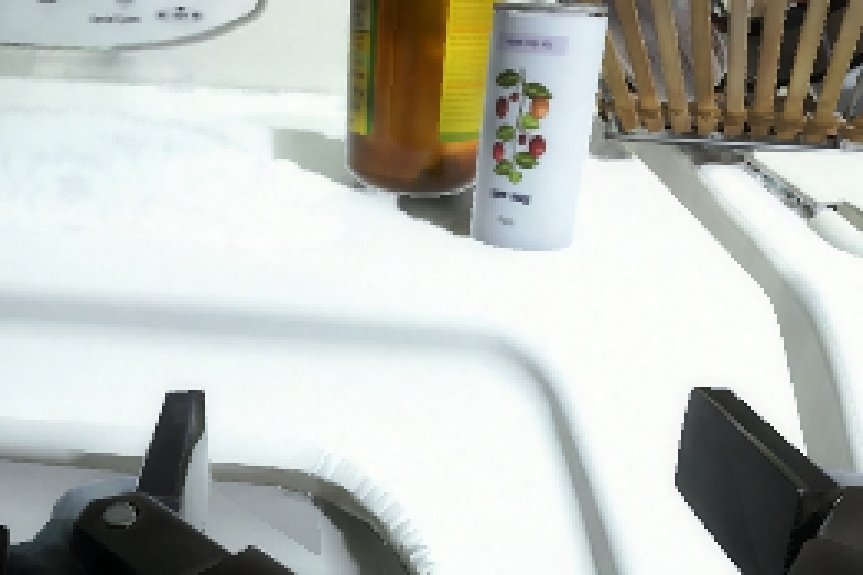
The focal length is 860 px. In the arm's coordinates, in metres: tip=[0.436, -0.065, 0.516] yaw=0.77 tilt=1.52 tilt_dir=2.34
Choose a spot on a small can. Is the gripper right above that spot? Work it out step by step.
Small can: at (534, 206)
Where the gripper would land: below the picture
Error right in the picture ~ 0.060 m
Error up in the picture ~ 0.158 m
Picture right, in the arm's axes = (cos(yaw), sin(yaw)) = (cos(0.77), sin(0.77)) = (0.718, 0.696)
Picture up, in the arm's axes = (-sin(yaw), cos(yaw)) = (-0.696, 0.718)
Move = error right * picture right + error up * picture up = 0.060 * (0.718, 0.696) + 0.158 * (-0.696, 0.718) = (-0.067, 0.155) m
Target = tip + move = (0.436, -0.065) + (-0.067, 0.155) = (0.369, 0.090) m
Length of the move = sqrt((-0.067)**2 + 0.155**2) = 0.169 m
Lined up (within 0.02 m)? 0.169 >= 0.02, so no
